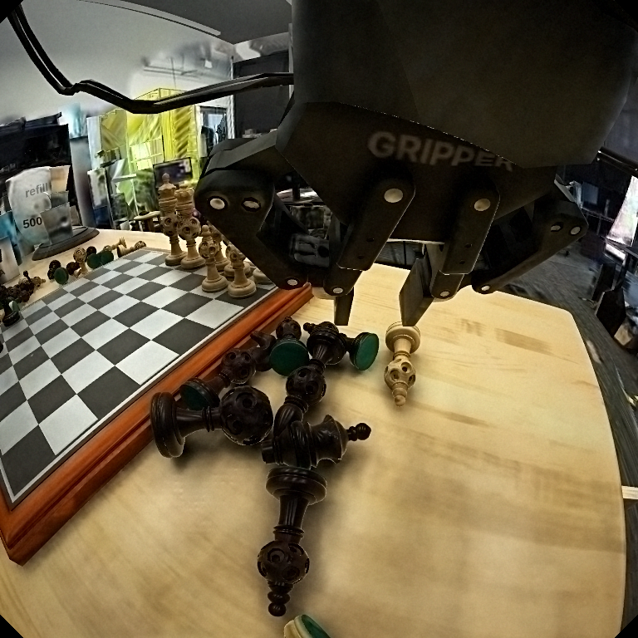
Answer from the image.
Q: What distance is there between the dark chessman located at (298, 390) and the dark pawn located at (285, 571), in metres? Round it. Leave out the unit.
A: 0.11
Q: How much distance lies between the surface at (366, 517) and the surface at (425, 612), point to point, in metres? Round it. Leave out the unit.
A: 0.06
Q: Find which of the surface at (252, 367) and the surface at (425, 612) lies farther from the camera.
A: surface at (252, 367)
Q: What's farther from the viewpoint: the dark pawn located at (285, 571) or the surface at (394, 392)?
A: surface at (394, 392)
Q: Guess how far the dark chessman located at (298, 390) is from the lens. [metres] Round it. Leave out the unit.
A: 0.18
